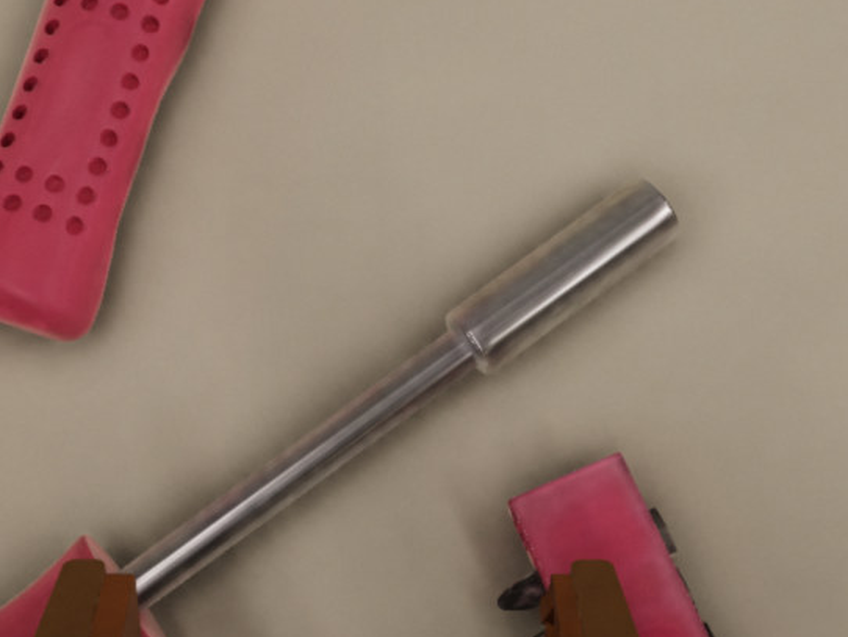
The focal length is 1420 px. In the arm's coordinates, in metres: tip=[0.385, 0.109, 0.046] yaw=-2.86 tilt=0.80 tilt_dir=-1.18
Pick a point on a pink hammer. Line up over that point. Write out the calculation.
Pink hammer: at (82, 80)
Where the gripper would land: (382, 634)
Gap right in the picture ≈ -0.041 m
Gap up in the picture ≈ 0.077 m
Picture right, in the arm's axes = (cos(yaw), sin(yaw)) = (cos(-2.86), sin(-2.86)) = (-0.961, -0.278)
Picture up, in the arm's axes = (-sin(yaw), cos(yaw)) = (0.278, -0.961)
Move = gap right · picture right + gap up · picture up = -0.041 · (-0.961, -0.278) + 0.077 · (0.278, -0.961) = (0.061, -0.063) m
Goal = tip + move = (0.385, 0.109) + (0.061, -0.063) = (0.446, 0.046) m
Length of the move = √(0.061² + (-0.063)²) = 0.088 m
Already lined up (within 0.02 m)? 0.088 ≥ 0.02, so no
